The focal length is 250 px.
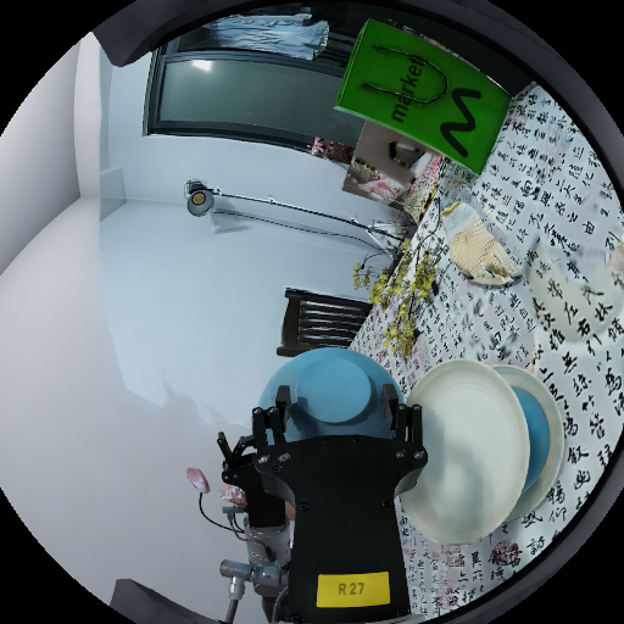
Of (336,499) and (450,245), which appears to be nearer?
(336,499)

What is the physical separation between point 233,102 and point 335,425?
199.7 centimetres

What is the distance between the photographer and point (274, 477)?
0.324ft

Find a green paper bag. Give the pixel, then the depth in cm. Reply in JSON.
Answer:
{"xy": [433, 88], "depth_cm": 23.1}

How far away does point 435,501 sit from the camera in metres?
0.20

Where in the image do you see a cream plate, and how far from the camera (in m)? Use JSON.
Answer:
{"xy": [506, 372], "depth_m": 0.225}

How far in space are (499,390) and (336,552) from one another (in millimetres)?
197

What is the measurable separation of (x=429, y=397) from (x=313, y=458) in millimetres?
221

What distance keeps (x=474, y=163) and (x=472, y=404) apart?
0.38 meters

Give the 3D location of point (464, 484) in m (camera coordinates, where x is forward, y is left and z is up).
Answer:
(0.172, -0.155, -0.175)

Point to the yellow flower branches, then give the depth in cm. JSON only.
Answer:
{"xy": [377, 293], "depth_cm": 47.7}

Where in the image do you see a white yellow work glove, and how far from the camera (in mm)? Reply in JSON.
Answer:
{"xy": [494, 261], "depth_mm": 272}

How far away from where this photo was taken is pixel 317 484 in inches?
3.69

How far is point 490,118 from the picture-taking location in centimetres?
24.3

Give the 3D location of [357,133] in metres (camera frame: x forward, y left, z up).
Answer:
(1.432, -0.329, 1.286)

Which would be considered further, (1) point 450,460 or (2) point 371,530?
(1) point 450,460

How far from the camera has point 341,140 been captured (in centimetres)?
148.1

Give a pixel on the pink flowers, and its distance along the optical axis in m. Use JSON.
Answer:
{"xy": [195, 474], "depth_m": 0.439}

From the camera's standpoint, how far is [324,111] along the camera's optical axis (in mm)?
1322

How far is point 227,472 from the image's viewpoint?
202mm

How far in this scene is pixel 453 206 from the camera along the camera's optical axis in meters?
0.35

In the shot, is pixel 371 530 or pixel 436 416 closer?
pixel 371 530
